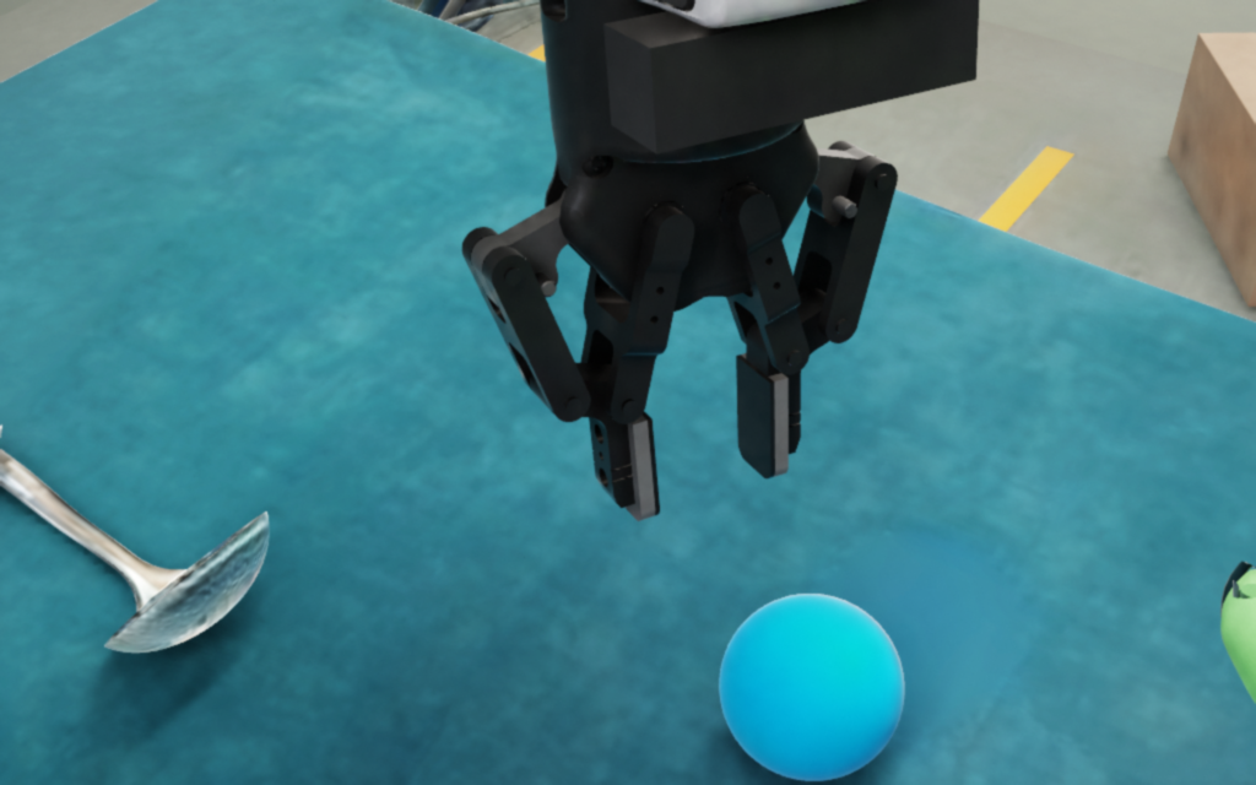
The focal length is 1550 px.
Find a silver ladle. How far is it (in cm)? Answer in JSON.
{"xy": [223, 574], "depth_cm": 54.7}
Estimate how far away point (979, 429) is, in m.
0.68
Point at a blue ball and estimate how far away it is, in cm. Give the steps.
Location: (827, 667)
Edge pixels: (745, 620), (878, 753)
Size in pixels = sqrt((878 - 745)^2 + (753 - 620)^2) = 188 px
Real size: about 6.1 cm
Distance from the camera = focal length * real size / size in pixels = 1550 * 6.1 / 188 = 50.3 cm
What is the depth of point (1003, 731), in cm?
55.2
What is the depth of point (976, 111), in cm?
229.9
